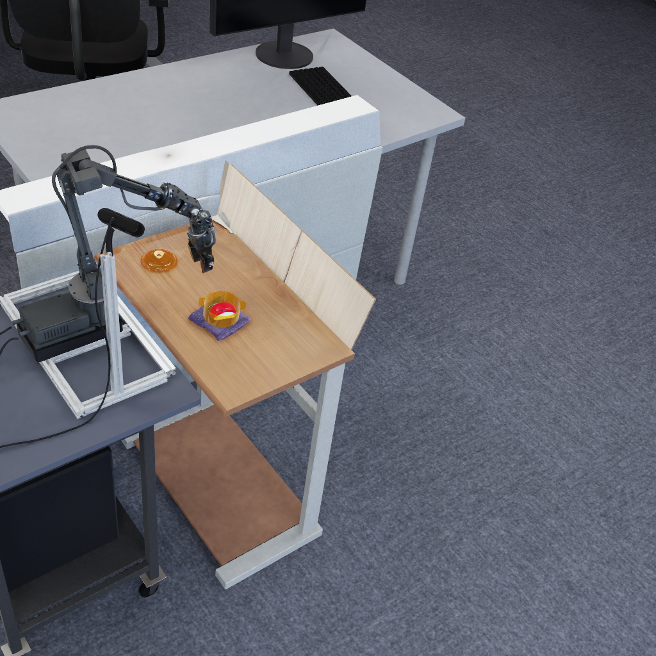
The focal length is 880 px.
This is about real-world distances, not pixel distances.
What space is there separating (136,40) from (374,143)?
4.532ft

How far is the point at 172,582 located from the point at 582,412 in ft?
4.760

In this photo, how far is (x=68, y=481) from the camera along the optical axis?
193.7cm

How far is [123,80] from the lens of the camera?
2.790 meters

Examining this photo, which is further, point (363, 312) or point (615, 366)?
point (615, 366)

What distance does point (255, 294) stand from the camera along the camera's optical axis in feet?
6.863

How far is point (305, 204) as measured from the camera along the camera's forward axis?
102.65 inches

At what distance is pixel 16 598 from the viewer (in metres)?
2.048

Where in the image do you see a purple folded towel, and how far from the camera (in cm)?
[198, 315], 199.2 cm

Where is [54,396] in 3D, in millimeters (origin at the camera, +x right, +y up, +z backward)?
(-565, -141, -1813)

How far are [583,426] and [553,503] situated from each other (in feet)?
1.179

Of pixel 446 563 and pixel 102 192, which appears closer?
pixel 102 192

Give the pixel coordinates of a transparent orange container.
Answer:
[226,298]

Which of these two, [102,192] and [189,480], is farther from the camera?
[189,480]

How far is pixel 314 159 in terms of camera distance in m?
2.532

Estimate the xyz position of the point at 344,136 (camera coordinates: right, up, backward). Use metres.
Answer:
(0.048, 0.561, -2.567)

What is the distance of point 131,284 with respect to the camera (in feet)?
6.790

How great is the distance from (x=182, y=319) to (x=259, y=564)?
74.2 centimetres

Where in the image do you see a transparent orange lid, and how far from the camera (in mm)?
[161,256], 2121 mm

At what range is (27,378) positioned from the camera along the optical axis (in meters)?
1.841
